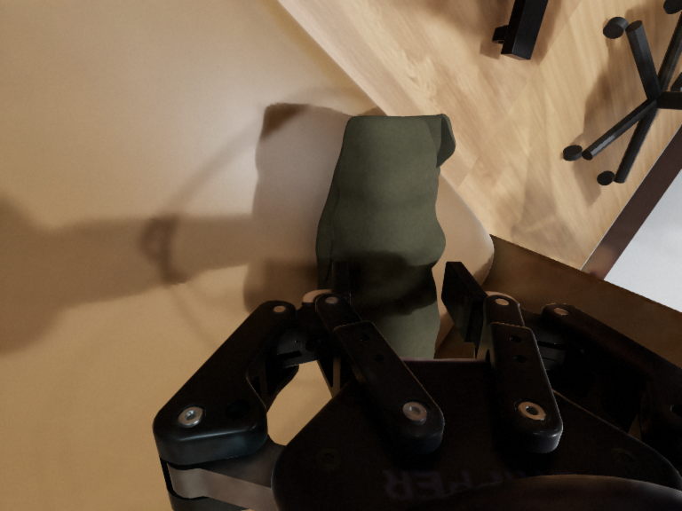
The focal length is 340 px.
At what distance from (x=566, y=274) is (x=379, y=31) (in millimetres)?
577

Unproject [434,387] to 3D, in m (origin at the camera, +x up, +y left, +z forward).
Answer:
(-0.034, -0.024, 0.088)

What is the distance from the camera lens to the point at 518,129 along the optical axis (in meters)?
1.02

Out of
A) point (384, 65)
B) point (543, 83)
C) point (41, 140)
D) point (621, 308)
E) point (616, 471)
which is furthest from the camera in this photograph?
point (543, 83)

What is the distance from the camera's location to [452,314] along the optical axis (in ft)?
0.51

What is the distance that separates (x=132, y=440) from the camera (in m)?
0.22

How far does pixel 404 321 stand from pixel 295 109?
0.415 feet

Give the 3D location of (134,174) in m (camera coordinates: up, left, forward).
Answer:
(0.038, 0.096, 0.160)

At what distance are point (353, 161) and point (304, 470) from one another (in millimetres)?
122

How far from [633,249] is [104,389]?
208.6 centimetres

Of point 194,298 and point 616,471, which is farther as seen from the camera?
point 194,298

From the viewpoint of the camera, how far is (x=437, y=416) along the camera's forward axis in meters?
0.07

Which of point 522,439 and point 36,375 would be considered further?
point 36,375

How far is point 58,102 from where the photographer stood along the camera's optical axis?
0.14m

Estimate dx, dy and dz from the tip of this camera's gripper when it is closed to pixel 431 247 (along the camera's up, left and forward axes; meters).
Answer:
(0.014, -0.016, -0.012)

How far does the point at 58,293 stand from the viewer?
158 mm

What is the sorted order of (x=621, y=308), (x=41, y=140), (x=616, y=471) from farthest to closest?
(x=621, y=308)
(x=41, y=140)
(x=616, y=471)

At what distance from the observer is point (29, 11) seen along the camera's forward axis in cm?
12.3

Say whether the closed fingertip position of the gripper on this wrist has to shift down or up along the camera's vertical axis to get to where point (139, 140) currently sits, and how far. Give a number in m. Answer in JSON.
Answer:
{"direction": "up", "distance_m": 0.064}

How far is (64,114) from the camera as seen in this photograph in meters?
0.14

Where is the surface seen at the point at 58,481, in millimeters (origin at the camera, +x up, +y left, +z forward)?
(-134, 167, 203)

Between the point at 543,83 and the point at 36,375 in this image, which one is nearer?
the point at 36,375

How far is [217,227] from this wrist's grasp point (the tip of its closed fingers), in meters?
0.10

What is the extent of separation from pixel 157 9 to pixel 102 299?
5.23 inches

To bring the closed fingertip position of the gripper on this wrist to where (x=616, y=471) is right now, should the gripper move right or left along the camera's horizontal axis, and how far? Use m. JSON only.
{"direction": "right", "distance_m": 0.028}

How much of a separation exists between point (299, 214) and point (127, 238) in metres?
0.09

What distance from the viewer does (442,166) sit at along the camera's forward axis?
0.91 metres
